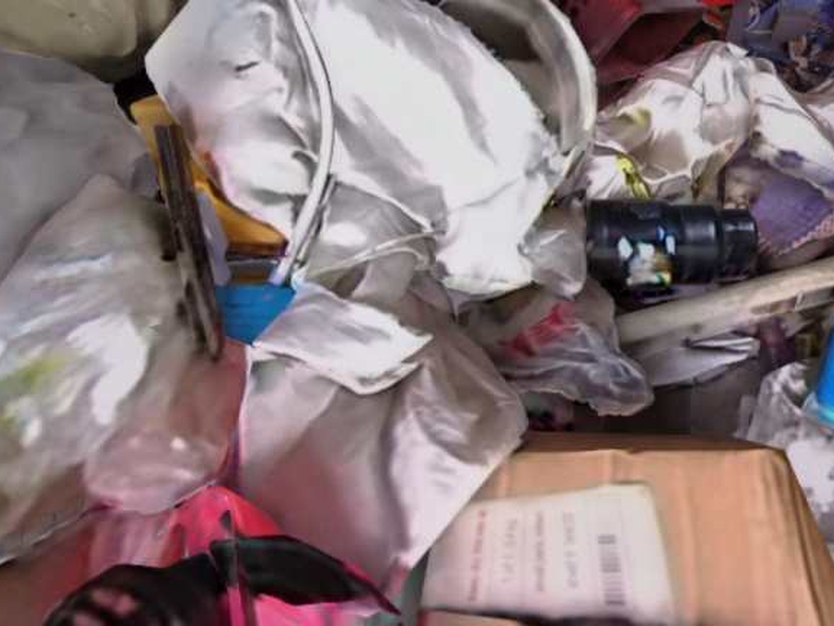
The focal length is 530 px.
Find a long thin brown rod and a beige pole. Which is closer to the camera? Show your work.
Long thin brown rod: pixel (204, 306), depth ≈ 23.1 cm
Beige pole: pixel (757, 307), depth ≈ 35.7 cm
Comparison: 23.1 < 35.7
Closer to the camera: long thin brown rod
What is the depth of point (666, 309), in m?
0.358
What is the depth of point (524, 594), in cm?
20.9
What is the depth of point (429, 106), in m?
0.346
